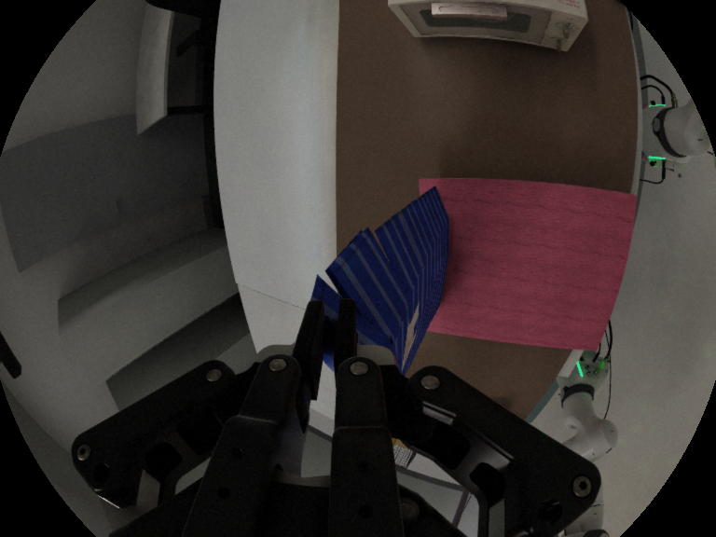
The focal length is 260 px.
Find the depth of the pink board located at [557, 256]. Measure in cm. 42.0 centimetres
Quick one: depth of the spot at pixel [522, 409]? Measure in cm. 71.3 centimetres
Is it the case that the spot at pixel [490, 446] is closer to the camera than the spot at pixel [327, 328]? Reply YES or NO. YES
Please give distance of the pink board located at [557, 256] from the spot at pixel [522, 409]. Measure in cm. 64.4 centimetres
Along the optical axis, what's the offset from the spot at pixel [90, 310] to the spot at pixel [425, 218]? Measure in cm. -61.3 centimetres
